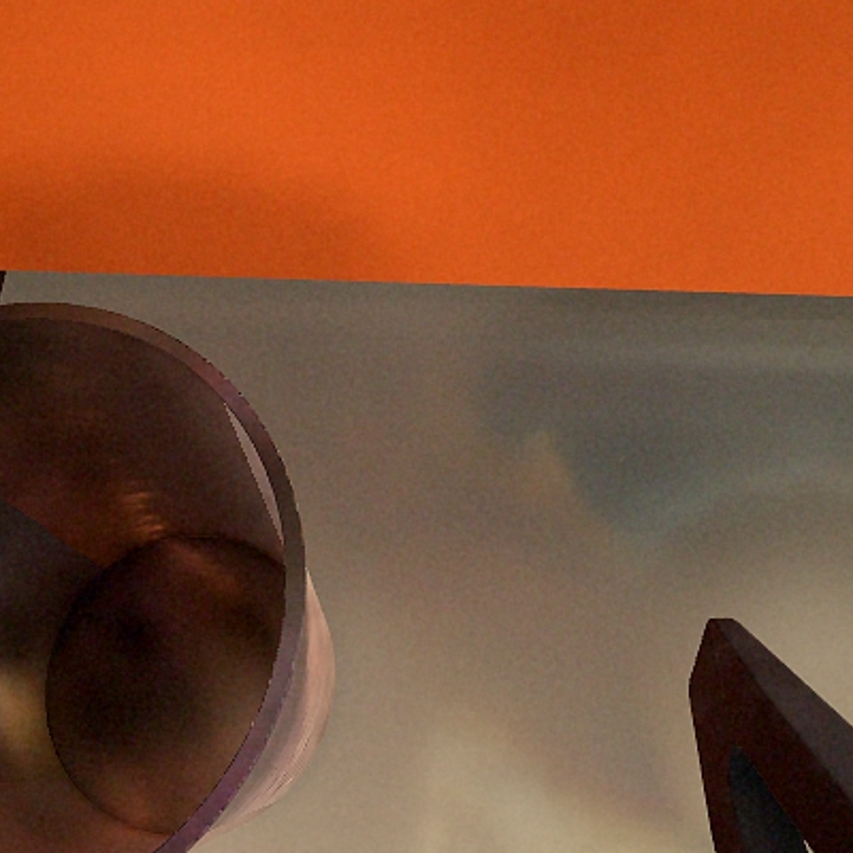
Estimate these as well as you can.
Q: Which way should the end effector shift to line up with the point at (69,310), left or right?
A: Left.
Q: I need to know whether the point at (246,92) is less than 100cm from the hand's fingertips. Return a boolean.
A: True
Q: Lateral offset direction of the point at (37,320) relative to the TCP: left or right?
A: Left.
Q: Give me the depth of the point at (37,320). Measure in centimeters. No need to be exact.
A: 45cm.
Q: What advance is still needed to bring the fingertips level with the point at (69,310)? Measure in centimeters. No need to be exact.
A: 30cm.
